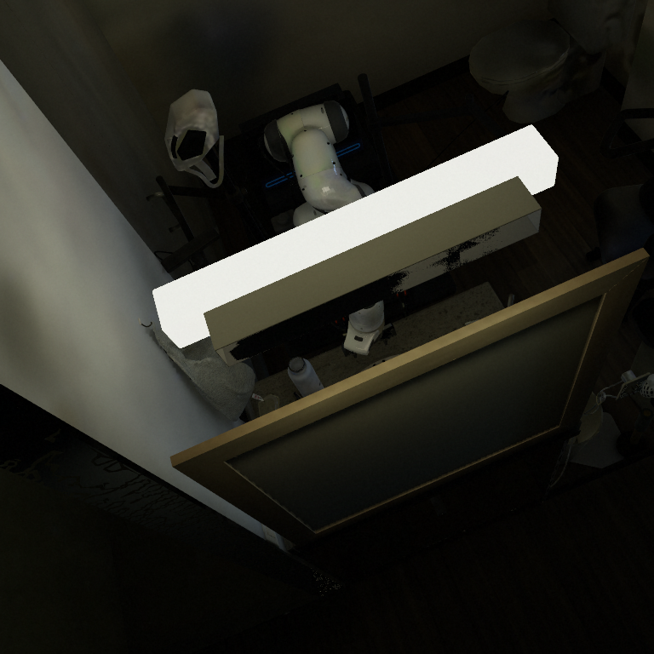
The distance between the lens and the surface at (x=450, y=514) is 246 centimetres.
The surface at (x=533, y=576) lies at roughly 241 centimetres from the camera.
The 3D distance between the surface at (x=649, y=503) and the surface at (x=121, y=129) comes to 246 centimetres.
